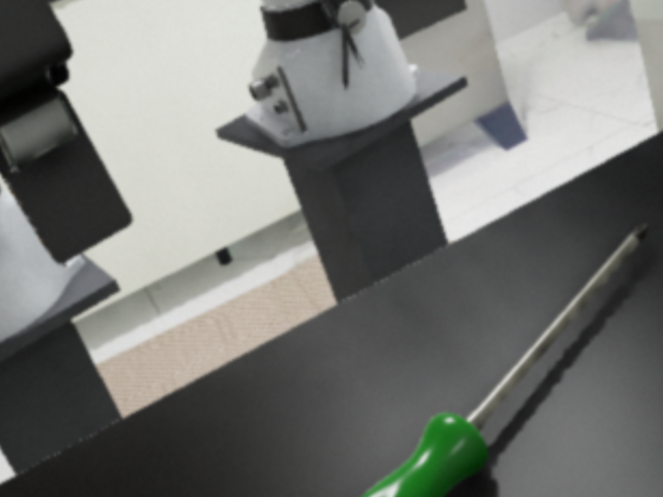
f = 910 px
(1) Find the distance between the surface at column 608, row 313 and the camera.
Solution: 394 mm.
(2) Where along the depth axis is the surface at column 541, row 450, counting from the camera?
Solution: 338 mm.
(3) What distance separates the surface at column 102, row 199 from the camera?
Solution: 215 mm.
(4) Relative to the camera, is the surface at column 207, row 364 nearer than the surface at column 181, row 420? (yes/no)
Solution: No.
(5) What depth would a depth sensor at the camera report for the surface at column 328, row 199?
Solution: 1030 mm.
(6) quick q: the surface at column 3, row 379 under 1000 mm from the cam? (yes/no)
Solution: Yes.
